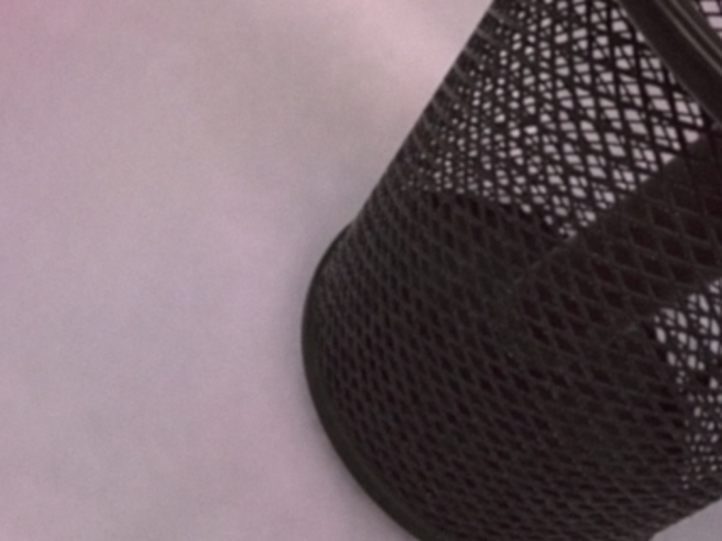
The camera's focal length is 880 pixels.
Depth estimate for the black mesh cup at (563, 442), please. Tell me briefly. I'd estimate 4.6 in.
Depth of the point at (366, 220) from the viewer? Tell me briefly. The depth is 5.8 in.
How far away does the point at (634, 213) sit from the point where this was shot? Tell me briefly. Depth: 4.9 in.
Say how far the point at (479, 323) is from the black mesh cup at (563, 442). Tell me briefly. Roughly 2.5 in.
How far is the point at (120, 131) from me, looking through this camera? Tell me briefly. The depth is 7.0 in.
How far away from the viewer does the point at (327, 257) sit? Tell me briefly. That's 6.7 in.
